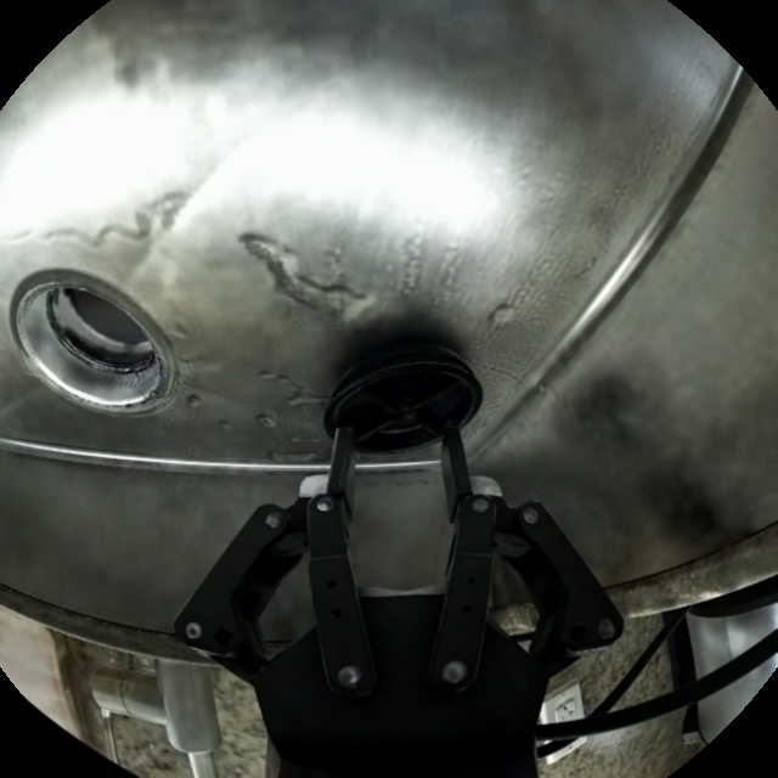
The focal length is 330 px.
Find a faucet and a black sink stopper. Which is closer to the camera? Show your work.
Faucet: pixel (187, 703), depth: about 13.7 cm
Black sink stopper: pixel (399, 392), depth: about 16.9 cm
Compare the depths: 13.7 < 16.9
Answer: faucet
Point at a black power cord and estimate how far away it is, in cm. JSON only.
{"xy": [681, 612], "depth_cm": 10.4}
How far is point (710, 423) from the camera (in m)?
0.083
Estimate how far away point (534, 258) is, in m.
0.117
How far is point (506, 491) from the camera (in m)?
0.215
